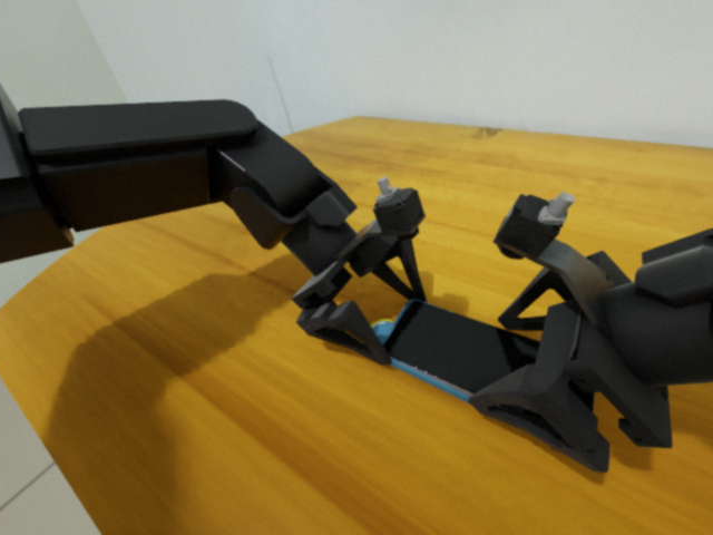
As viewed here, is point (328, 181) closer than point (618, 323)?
No

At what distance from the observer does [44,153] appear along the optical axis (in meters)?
0.18

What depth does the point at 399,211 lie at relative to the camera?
209mm

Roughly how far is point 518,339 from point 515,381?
11.1 centimetres

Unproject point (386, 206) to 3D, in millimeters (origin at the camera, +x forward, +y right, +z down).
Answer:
(214, 19, -41)

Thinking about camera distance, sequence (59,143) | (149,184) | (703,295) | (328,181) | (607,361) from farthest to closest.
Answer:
1. (328,181)
2. (149,184)
3. (59,143)
4. (607,361)
5. (703,295)

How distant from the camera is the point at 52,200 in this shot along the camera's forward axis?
20.4 centimetres

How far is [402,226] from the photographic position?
217 mm

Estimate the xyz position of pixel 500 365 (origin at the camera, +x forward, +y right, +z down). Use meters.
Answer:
(0.267, 0.120, 0.081)

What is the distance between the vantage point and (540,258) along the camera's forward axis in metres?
0.18

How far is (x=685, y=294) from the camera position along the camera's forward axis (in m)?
0.15

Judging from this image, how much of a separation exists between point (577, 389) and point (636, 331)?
0.10 m

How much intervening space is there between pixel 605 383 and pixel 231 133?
28.8 cm

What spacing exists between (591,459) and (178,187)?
0.33 meters

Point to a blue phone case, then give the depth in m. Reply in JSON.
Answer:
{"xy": [407, 370], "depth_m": 0.279}

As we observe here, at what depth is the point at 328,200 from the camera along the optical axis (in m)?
0.27

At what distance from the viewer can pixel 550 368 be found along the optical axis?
0.17 metres

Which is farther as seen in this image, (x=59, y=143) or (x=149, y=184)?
(x=149, y=184)
